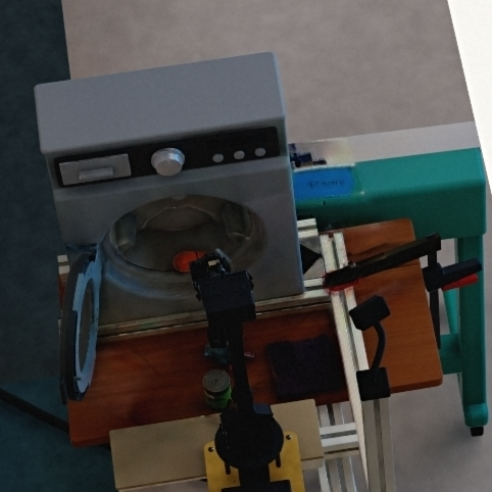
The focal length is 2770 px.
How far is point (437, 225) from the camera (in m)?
4.675
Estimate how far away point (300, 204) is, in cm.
457.7
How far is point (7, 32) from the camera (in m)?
5.822
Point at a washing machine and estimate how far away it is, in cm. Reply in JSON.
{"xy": [206, 129], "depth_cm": 412.1}
